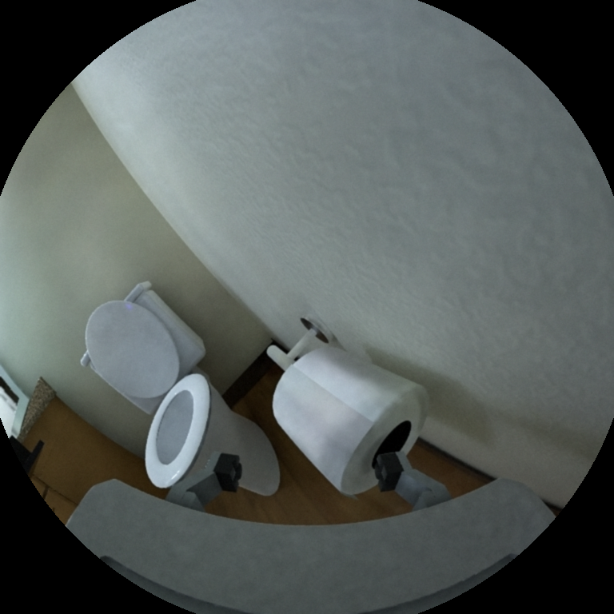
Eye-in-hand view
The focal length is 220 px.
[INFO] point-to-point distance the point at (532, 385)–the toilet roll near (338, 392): 0.13 metres
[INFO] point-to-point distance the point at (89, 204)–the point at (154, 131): 0.96 metres
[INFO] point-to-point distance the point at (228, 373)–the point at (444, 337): 1.15 metres
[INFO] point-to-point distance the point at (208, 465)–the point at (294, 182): 0.16 metres
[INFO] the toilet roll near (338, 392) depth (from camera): 0.15 metres
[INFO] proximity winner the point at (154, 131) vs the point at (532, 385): the point at (532, 385)
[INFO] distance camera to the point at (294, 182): 0.11 metres
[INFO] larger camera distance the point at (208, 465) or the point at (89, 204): the point at (89, 204)
